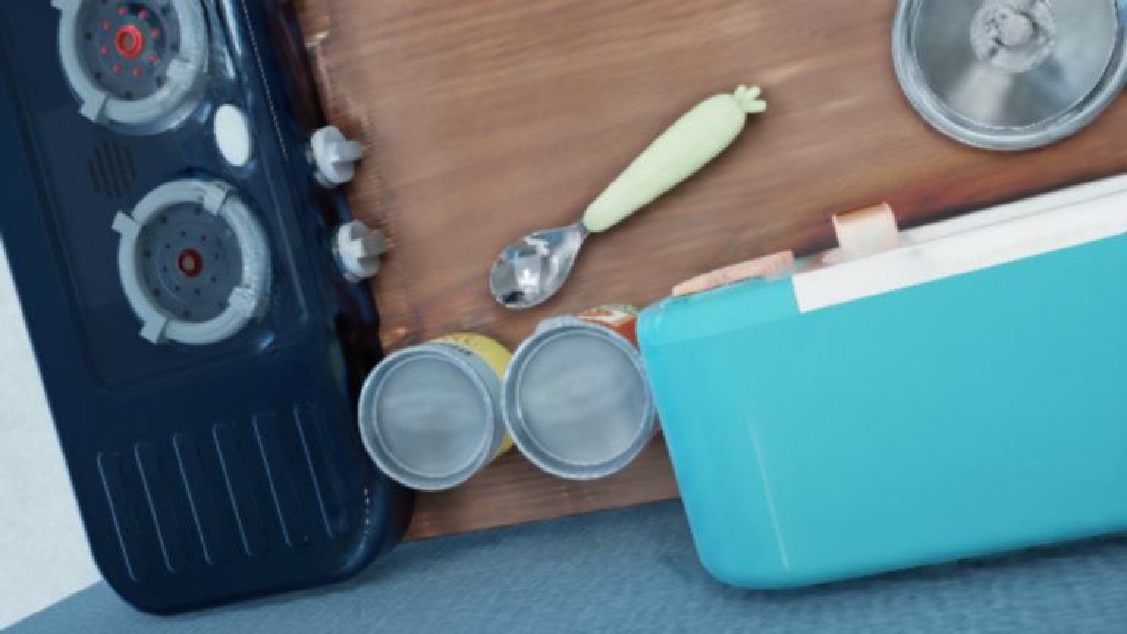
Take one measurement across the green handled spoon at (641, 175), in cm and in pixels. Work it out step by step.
Real size: about 15.2 cm
Edge pixels: (496, 299), (746, 86)
Apparent size = sqrt((746 - 496)^2 + (299 - 86)^2) = 328 px
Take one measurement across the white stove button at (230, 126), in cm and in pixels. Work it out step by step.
Real size: about 3.0 cm
Edge pixels: (223, 105), (243, 165)
Apparent size = sqrt((243 - 223)^2 + (165 - 105)^2) = 63 px
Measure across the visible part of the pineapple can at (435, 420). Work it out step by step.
Real size: about 6.8 cm
Edge pixels: (433, 340), (438, 490)
Apparent size = sqrt((438 - 433)^2 + (490 - 340)^2) = 150 px
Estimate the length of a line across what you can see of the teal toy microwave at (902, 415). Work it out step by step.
Real size: about 12.2 cm
Edge pixels: (874, 204), (923, 569)
Apparent size = sqrt((923 - 874)^2 + (569 - 204)^2) = 368 px
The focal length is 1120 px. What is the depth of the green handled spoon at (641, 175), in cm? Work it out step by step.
Depth = focal length * real size / apparent size = 1120 * 15.2 / 328 = 51.9 cm
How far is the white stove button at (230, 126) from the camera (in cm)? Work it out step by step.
Depth = focal length * real size / apparent size = 1120 * 3.0 / 63 = 53.3 cm
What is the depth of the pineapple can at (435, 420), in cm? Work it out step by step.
Depth = focal length * real size / apparent size = 1120 * 6.8 / 150 = 50.8 cm
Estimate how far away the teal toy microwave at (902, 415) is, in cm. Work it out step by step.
Depth = focal length * real size / apparent size = 1120 * 12.2 / 368 = 37.1 cm
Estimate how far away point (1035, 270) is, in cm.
34.0
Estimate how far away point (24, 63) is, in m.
0.56
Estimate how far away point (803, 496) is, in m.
0.37
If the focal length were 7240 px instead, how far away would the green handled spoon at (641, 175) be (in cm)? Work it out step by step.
Depth = focal length * real size / apparent size = 7240 * 15.2 / 328 = 335.5 cm
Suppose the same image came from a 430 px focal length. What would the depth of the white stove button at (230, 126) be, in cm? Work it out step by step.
Depth = focal length * real size / apparent size = 430 * 3.0 / 63 = 20.5 cm
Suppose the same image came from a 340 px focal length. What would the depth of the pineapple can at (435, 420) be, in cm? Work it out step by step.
Depth = focal length * real size / apparent size = 340 * 6.8 / 150 = 15.4 cm
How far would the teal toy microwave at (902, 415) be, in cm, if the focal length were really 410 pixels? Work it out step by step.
Depth = focal length * real size / apparent size = 410 * 12.2 / 368 = 13.6 cm
